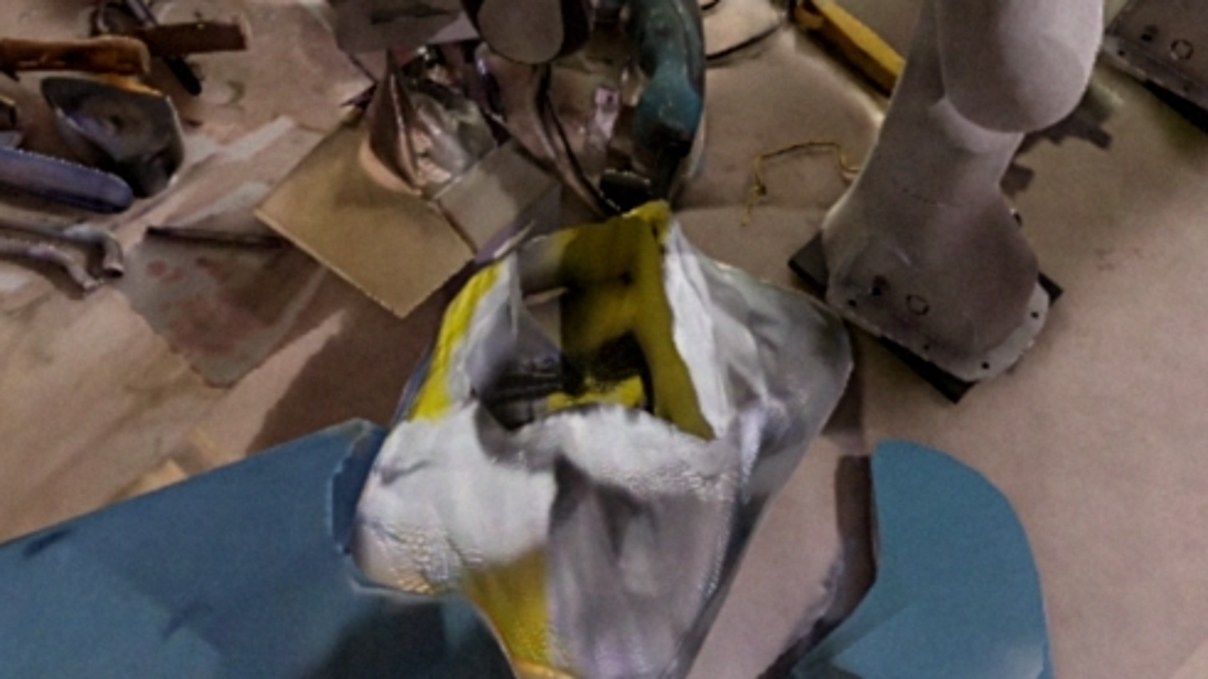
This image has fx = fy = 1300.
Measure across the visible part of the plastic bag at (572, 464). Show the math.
True size ~ 27.8 cm
Edge pixels: (411, 376), (745, 558)
Size in the image = sqrt((745 - 411)**2 + (558 - 376)**2) = 380 px
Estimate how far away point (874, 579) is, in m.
1.083
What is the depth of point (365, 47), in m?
1.125
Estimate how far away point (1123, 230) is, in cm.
128.4
